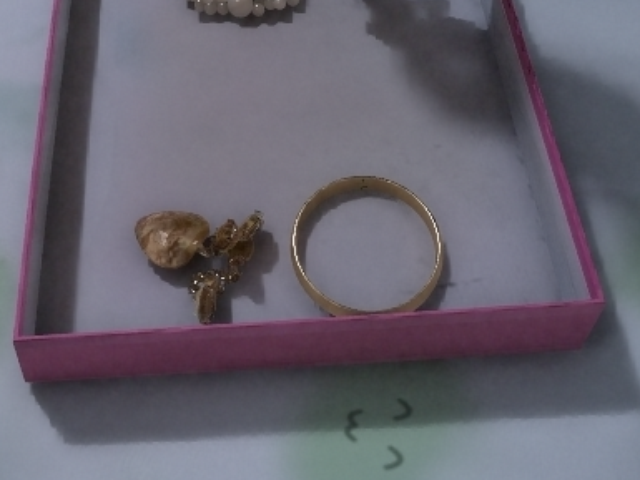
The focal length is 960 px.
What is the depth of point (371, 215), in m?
0.369
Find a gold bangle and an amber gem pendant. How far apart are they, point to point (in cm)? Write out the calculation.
Gold bangle: at (329, 188), depth ~ 37.1 cm
Amber gem pendant: at (168, 231), depth ~ 35.5 cm
Offset in the image plane ~ 6.4 cm
Depth offset = 37.1 - 35.5 = 1.6 cm
Distance = sqrt(offset in the image plane**2 + depth offset**2) = sqrt(6.4**2 + 1.6**2) = 6.6 cm
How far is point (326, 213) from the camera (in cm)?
37.1
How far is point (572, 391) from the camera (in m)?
0.323
